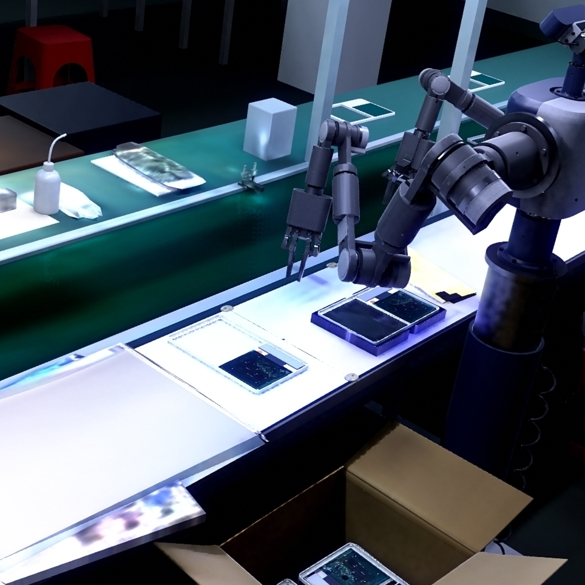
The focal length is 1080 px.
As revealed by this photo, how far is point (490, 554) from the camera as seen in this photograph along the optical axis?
2.134 meters

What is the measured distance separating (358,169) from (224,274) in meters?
0.921

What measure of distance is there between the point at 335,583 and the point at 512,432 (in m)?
0.607

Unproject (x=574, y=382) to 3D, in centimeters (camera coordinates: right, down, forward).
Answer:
(84.6, 26.9, 325.1)

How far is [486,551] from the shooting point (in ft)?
9.836

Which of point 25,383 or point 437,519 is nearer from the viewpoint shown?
point 25,383

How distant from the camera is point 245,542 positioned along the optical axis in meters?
2.146

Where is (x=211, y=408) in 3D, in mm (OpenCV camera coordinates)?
(-156, 223, 2091)

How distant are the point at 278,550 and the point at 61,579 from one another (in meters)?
0.551

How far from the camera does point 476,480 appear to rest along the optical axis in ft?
7.710

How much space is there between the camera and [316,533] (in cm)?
238.2

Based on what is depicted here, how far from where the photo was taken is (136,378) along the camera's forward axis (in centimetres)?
214.3

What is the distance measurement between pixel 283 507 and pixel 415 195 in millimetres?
685

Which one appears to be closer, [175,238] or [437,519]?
[437,519]

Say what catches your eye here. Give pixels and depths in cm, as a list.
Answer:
- yellow sheet (426, 281): 275.9 cm
- wash bottle (46, 192): 277.0 cm

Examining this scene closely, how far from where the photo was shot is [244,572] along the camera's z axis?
200.3 centimetres

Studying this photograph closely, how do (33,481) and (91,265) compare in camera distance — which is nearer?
(33,481)

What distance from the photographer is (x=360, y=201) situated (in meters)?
3.204
